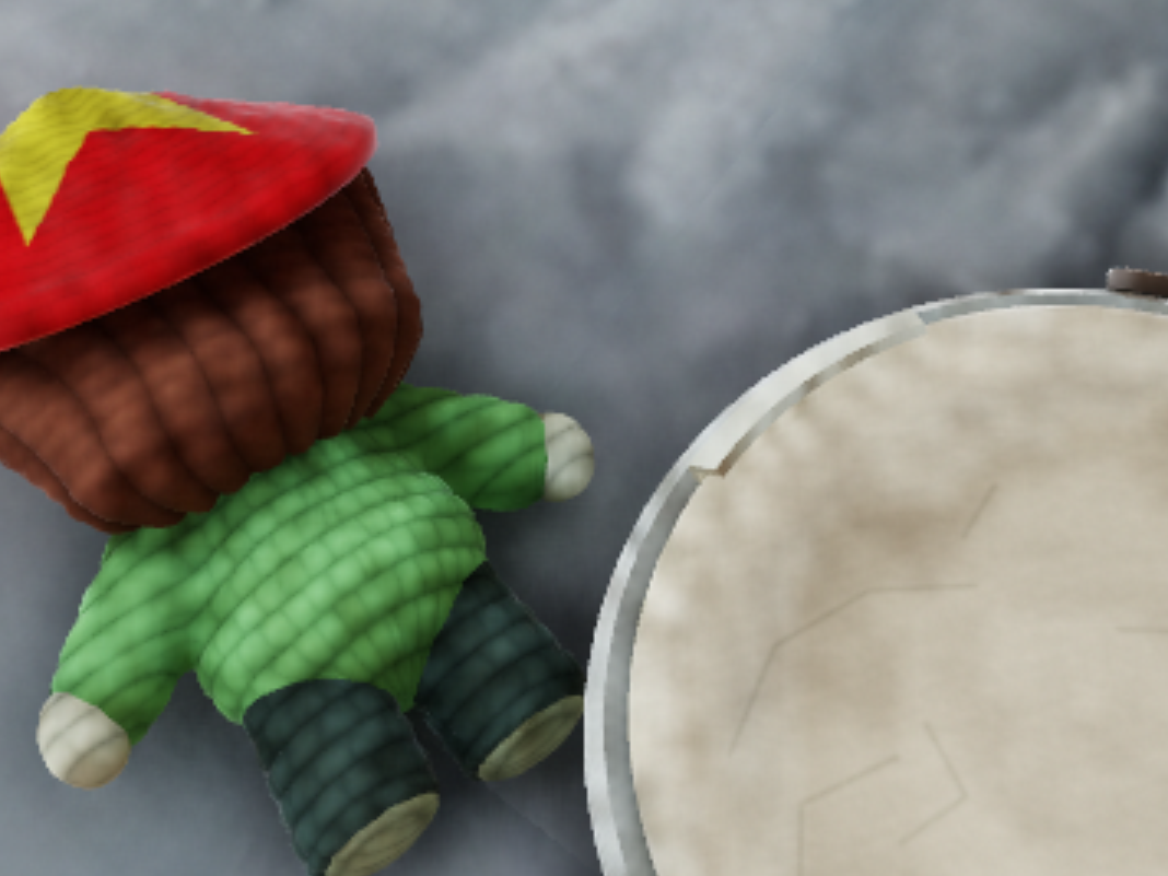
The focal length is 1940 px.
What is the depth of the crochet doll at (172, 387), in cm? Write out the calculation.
Real size: about 9.6 cm
Edges: (0, 134), (439, 780)
Size in the image = sqrt((439 - 0)^2 + (780 - 134)^2) = 781 px
Depth = focal length * real size / size in the image = 1940 * 9.6 / 781 = 23.8 cm
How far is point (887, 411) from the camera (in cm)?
21.0
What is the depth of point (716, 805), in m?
0.198
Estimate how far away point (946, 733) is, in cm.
19.4
